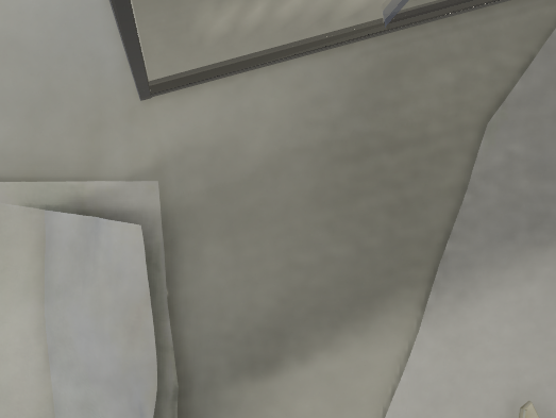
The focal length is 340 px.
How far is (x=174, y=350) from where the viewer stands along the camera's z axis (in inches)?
2.87

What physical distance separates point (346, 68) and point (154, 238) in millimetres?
58

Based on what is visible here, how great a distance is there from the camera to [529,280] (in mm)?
99

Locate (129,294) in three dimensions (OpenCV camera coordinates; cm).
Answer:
(-2.8, 1.6, 5.6)

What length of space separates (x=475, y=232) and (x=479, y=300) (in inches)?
0.65

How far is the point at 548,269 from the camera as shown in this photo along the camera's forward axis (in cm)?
10.0

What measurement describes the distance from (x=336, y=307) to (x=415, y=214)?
0.093ft

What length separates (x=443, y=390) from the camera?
9.0 centimetres

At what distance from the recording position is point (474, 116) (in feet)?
0.326

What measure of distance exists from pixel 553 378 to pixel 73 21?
0.142 m

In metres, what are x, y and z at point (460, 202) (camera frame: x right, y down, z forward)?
(0.039, 0.002, 0.097)

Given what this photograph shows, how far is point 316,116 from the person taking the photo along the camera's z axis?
3.50 inches

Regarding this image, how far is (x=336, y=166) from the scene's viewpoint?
0.089 metres

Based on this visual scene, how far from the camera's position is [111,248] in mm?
57

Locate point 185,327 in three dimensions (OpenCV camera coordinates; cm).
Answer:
(-2.3, 2.9, 7.4)

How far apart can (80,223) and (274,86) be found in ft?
0.175

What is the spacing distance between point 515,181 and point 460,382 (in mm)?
49

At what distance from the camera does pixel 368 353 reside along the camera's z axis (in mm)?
86
